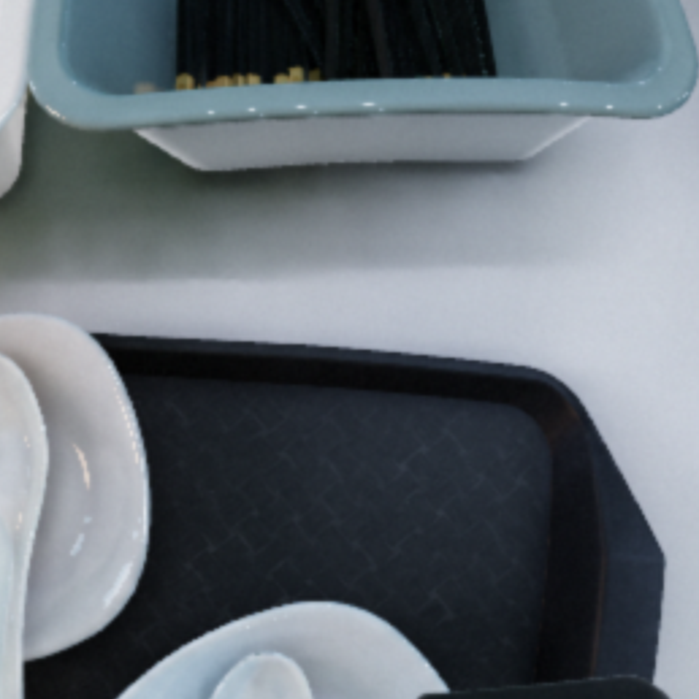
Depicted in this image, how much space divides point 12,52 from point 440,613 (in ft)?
0.815

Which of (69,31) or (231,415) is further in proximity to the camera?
(231,415)

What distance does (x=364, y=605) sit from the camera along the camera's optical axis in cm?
27.6

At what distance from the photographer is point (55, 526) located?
27.1cm

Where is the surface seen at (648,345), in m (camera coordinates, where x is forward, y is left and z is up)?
(0.315, -0.126, 0.003)

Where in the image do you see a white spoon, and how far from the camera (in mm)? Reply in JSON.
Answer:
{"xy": [9, 486], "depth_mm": 269}

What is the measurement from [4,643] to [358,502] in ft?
0.450

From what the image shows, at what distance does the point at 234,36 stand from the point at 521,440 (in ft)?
0.692

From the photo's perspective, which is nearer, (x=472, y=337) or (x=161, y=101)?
(x=161, y=101)

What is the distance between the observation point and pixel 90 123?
224mm

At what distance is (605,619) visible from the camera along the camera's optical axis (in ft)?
0.826

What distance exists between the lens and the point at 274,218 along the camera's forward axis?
320 mm

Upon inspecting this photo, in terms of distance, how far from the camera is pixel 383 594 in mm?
278

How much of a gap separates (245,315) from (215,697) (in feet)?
0.479

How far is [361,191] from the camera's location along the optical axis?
326mm

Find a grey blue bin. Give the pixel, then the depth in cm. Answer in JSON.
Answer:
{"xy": [559, 39], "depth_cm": 31.5}

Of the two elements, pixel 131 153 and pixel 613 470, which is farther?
pixel 131 153

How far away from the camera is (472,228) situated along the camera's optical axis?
1.063ft

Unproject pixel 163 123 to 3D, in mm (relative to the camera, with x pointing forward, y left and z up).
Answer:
(226, 54, 69)
